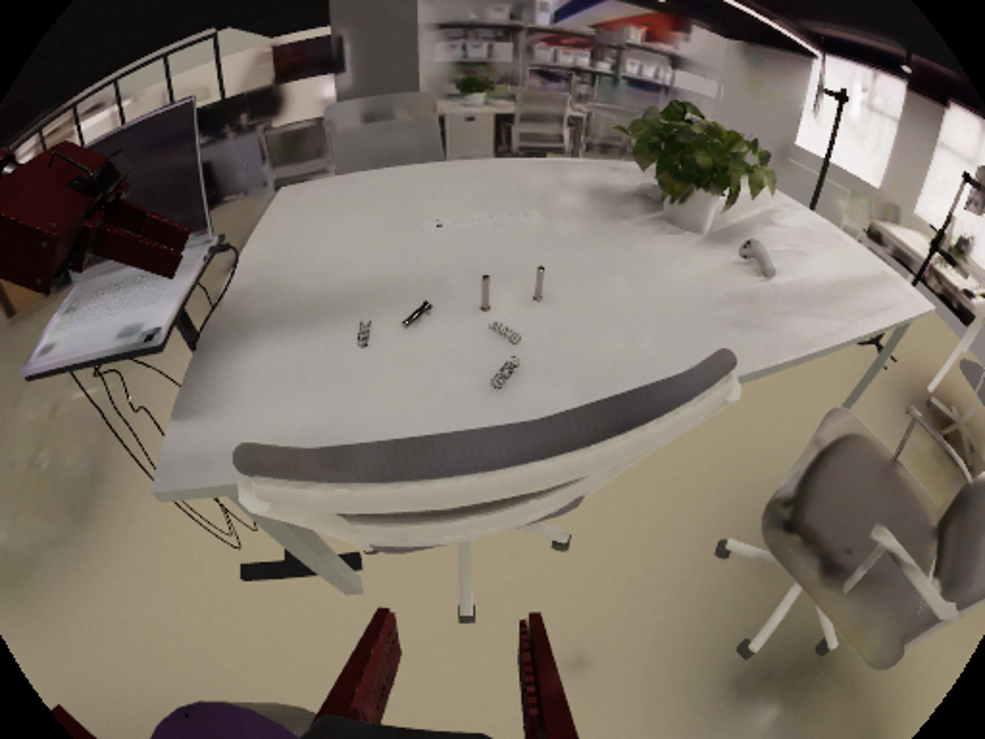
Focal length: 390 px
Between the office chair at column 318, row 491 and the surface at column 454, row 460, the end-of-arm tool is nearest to the surface at column 454, row 460.
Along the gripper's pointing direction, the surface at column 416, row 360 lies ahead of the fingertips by 41.6 cm.
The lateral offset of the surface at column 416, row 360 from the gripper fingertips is 9.3 cm left.
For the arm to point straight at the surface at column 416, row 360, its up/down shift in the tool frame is 8.9 cm up.
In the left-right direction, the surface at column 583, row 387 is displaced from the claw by 13.0 cm right.
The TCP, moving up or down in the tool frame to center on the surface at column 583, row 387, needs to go 5.5 cm up.
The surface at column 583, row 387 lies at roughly 49.0 cm from the camera.
